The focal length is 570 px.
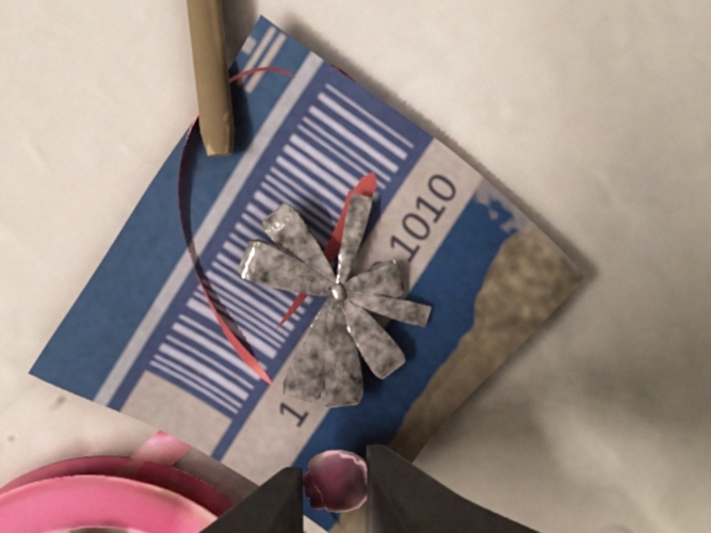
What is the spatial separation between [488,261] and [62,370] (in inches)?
2.87

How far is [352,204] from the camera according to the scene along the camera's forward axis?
0.09 m

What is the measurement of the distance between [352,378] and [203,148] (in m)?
0.05

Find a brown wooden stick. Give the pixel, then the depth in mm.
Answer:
(220,99), 89 mm

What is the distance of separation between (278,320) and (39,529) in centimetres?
5.3

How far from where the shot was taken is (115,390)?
94 mm

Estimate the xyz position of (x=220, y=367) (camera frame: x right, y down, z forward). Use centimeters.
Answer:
(-2.3, 1.7, 9.7)

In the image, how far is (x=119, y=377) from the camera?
94 mm

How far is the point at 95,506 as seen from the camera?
0.309ft

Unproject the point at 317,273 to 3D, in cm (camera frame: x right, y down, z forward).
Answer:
(-0.6, 0.1, 9.2)

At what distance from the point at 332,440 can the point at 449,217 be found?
0.142ft

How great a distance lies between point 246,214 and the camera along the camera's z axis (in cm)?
9.5

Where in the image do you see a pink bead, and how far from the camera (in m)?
(337, 483), 0.082 m

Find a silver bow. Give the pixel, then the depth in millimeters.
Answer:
(280, 264), 90 millimeters

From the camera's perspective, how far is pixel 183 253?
0.09m

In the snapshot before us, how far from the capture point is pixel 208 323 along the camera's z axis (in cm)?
9.6

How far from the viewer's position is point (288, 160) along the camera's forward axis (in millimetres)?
95
